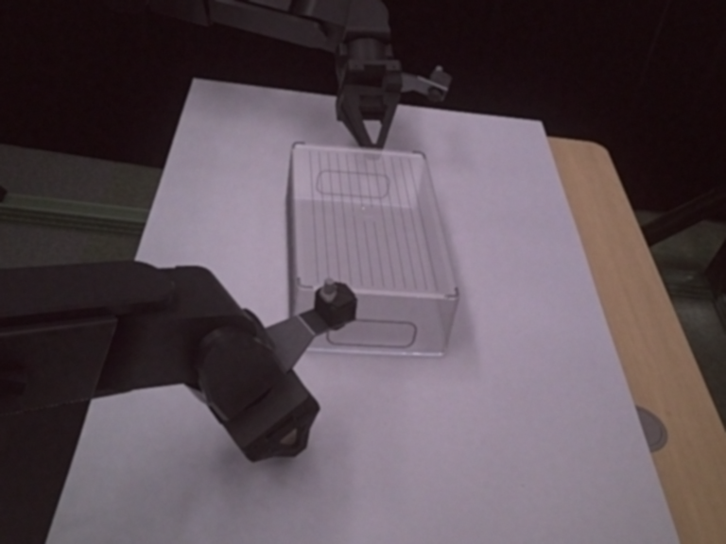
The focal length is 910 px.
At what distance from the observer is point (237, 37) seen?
2.05 metres

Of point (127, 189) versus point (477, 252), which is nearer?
point (477, 252)

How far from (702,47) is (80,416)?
64.07 inches

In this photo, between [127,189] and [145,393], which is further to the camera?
[127,189]

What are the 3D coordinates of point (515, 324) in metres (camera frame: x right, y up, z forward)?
(0.159, -0.055, 0.942)

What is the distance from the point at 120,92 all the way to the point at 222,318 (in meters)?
1.66

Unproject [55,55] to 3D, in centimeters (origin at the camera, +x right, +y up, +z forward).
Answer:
(-70.6, 49.8, 207.7)

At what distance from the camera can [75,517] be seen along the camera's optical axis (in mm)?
689

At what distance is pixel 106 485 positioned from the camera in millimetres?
715

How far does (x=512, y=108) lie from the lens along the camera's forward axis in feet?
7.25

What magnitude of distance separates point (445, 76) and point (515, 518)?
0.57m

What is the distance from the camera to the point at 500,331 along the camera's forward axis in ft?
3.05

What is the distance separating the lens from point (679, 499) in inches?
32.22

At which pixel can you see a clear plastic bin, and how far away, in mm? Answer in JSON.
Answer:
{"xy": [365, 207], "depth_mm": 931}

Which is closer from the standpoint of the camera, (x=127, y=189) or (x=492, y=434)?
(x=492, y=434)

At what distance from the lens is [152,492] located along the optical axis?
2.352 feet

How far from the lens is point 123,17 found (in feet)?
6.64

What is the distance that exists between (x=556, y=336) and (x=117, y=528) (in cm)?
47.6
